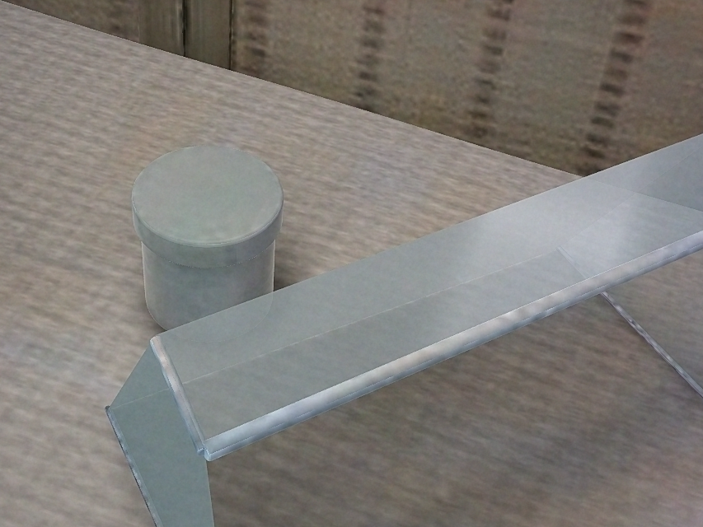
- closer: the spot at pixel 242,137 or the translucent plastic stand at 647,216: translucent plastic stand at 647,216
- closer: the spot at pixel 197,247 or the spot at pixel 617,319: spot at pixel 197,247
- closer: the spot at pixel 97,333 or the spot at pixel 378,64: spot at pixel 97,333
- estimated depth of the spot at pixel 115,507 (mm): 361
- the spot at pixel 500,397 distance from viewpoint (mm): 404
